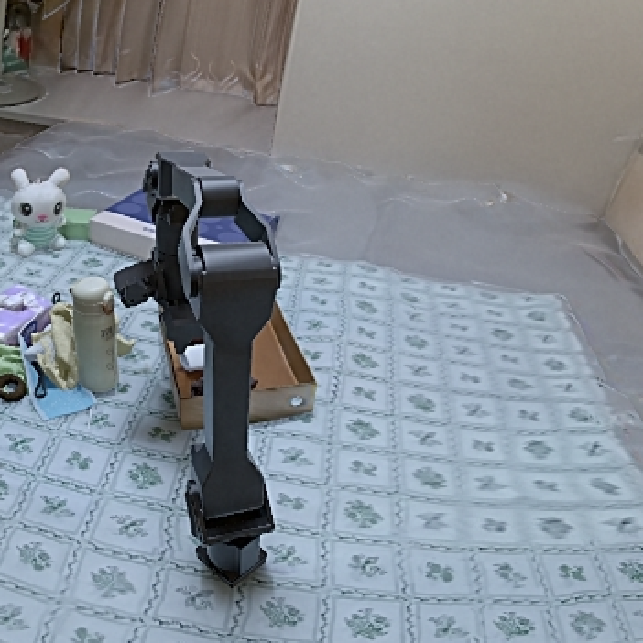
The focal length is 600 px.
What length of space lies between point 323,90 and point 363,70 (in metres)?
0.150

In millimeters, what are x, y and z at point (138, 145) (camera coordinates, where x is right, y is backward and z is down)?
(-612, -1832, -551)

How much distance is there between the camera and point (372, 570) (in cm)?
71.7

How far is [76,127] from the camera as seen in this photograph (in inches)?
74.96

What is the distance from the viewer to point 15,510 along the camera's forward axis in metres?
0.696

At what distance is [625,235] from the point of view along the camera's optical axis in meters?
1.790

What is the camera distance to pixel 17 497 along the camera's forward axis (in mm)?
714

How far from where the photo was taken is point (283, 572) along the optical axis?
0.699 m

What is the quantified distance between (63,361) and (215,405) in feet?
1.510

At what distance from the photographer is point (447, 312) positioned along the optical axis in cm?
127.7

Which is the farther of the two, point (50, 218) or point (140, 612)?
point (50, 218)

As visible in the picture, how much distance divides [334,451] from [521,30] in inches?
59.08

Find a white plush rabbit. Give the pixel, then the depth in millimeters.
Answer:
(41,218), 1166 millimeters

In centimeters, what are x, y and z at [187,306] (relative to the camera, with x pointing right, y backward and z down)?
(-16.9, -74.4, -1.6)

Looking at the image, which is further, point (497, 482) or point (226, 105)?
point (226, 105)

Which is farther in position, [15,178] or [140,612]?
[15,178]

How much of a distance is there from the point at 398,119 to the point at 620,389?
1.178m

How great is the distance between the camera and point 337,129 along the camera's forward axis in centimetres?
192.6

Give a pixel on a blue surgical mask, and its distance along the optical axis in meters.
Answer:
[59, 400], 0.878 meters

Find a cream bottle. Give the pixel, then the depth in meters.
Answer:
(96, 345), 0.864 meters
